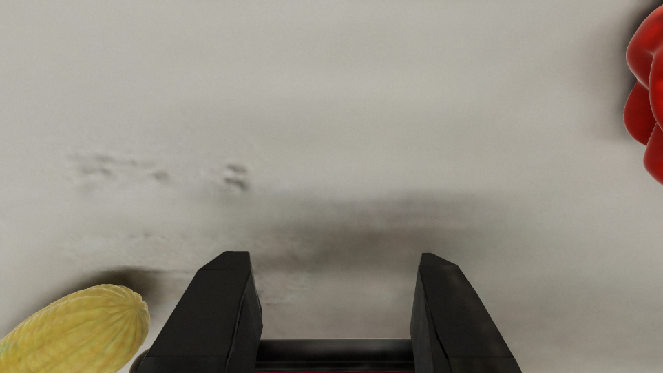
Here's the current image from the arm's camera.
Q: Check whether the spot at (41,221) sits less than 0.05 m away from the jaw tips.
1) Yes
2) No
A: 2) No
Q: What left-right shift would put the TCP in line with the spot at (122,7)?
1) right 0.048 m
2) left 0.048 m
A: 2) left 0.048 m
Q: Robot, how far are your fingertips from the spot at (413,162)?
1) 0.004 m
2) 0.042 m
3) 0.020 m
4) 0.009 m
A: 2) 0.042 m
Q: Say the depth of the spot at (122,7).
1) 0.100 m
2) 0.165 m
3) 0.270 m
A: 1) 0.100 m
